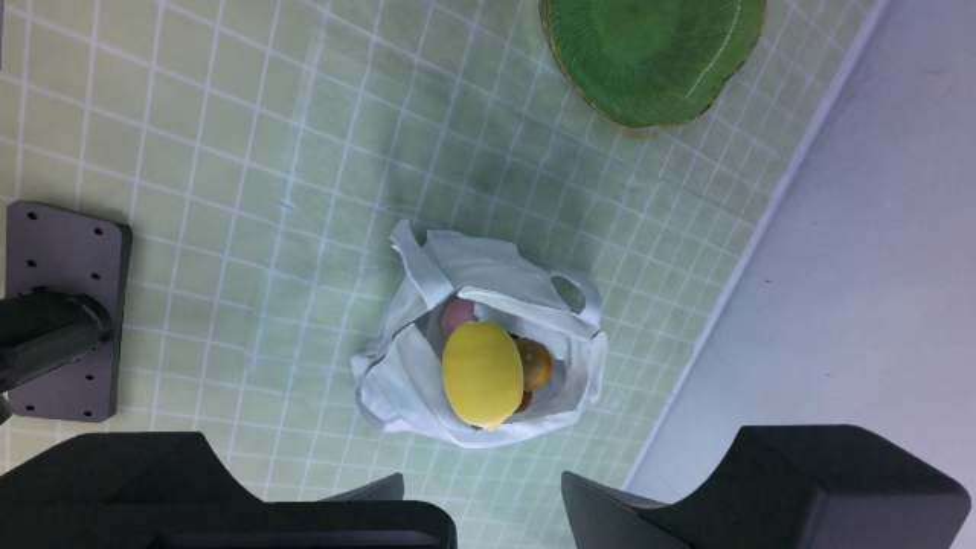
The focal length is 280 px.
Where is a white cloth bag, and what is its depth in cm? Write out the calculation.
Position in the image: (383, 383)
Endpoints: (385, 323), (603, 373)
Span in the image = √((603 − 385)² + (373 − 323)²) = 224 px
Real span ≈ 18.4 cm
Distance from the camera = focal length × real span / span in the image = 280 × 18.4 / 224 = 23.0 cm
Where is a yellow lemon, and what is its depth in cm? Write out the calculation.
Position in the image: (493, 389)
Endpoints: (482, 320), (482, 426)
Span in the image = 426 − 320 = 106 px
Real span ≈ 7.4 cm
Distance from the camera = focal length × real span / span in the image = 280 × 7.4 / 106 = 19.5 cm
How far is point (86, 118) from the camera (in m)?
0.222
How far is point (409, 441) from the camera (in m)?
0.361
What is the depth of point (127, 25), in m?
0.214
